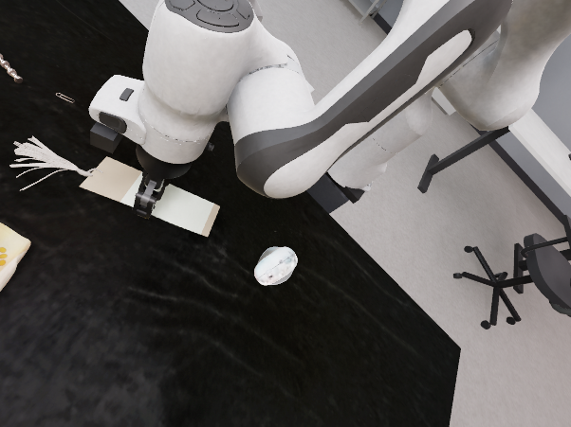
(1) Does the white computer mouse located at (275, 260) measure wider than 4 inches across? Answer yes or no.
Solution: No.
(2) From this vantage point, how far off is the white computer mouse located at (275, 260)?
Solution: Estimated at 21.2 inches.
